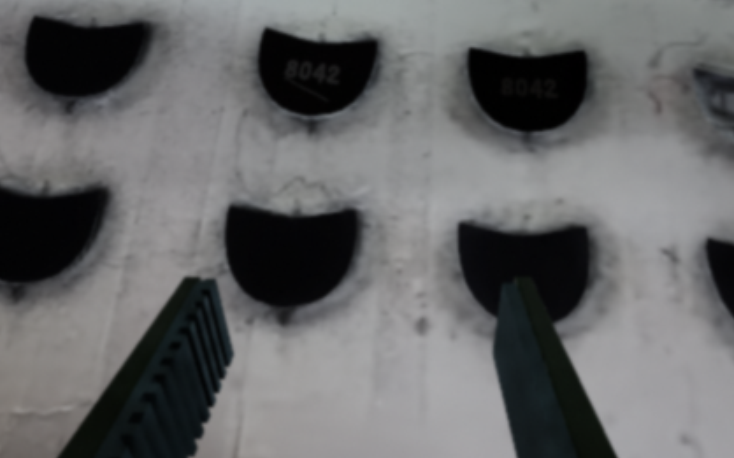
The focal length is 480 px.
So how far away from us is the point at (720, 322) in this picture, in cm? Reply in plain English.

It's roughly 18.0 cm from the lens.

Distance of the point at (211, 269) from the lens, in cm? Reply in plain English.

It's roughly 19.9 cm from the lens.

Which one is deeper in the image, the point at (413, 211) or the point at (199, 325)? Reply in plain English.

the point at (413, 211)

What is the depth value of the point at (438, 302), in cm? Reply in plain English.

About 18.9 cm.

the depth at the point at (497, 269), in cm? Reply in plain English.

18.9 cm, roughly.

